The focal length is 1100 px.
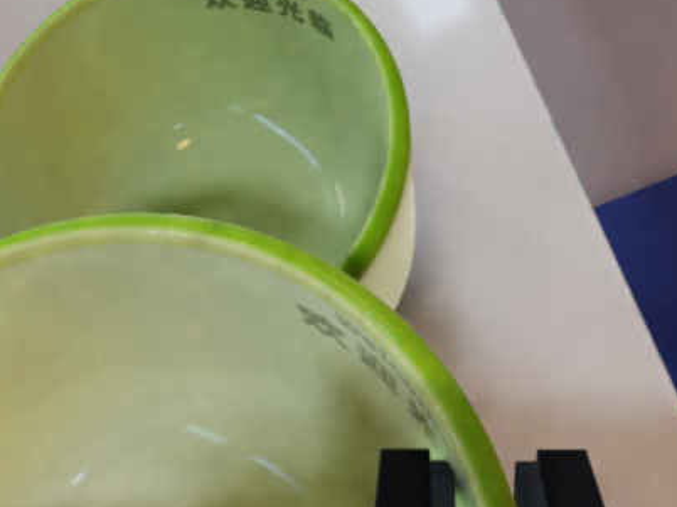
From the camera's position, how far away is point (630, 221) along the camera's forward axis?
3.534 ft

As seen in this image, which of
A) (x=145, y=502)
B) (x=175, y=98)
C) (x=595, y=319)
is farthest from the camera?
(x=175, y=98)

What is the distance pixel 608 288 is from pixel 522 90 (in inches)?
2.60

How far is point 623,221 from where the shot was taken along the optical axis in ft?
3.539

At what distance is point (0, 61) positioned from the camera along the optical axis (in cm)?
36.8

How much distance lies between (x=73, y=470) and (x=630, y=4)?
110.8cm

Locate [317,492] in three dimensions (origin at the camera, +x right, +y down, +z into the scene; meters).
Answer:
(-0.004, 0.041, 0.190)

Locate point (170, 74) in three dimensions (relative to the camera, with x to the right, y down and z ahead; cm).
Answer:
(-4.7, -5.0, 31.0)

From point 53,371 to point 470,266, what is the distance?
0.489 ft

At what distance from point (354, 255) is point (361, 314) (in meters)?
0.098

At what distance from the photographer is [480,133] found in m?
0.318

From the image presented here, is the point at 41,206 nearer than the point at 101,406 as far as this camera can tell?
No

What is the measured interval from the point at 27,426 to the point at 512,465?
0.139 m

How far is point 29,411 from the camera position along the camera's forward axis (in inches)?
7.36

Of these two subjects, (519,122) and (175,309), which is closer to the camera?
(175,309)

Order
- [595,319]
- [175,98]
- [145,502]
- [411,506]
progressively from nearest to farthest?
[411,506], [145,502], [595,319], [175,98]

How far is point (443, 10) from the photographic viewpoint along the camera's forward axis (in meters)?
0.335

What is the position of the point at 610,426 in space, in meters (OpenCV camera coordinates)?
(0.070, 0.045, 0.282)

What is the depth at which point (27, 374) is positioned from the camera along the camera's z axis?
180 mm

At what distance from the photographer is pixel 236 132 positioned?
319mm

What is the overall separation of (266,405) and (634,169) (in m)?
0.997

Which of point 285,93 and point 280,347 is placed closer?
point 280,347

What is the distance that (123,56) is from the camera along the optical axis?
299 mm
